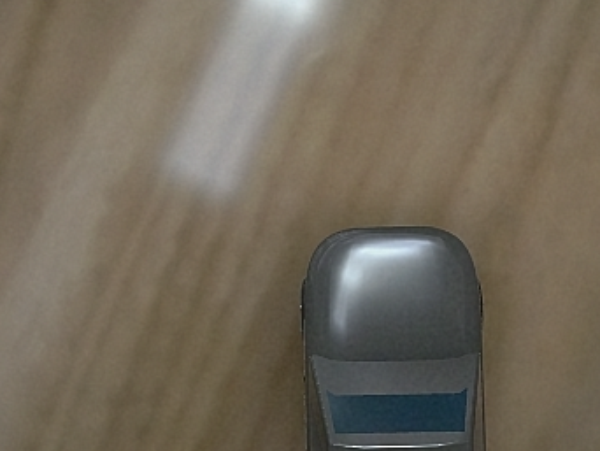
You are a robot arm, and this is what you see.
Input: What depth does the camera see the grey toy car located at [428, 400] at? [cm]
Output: 12.9
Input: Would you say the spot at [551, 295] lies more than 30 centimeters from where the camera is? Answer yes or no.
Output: No
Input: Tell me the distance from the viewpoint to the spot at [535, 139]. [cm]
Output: 14.9
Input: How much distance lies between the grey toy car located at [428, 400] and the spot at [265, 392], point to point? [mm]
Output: 33
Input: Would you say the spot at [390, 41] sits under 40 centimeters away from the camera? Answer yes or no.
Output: Yes
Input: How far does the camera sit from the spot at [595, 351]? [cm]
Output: 14.7
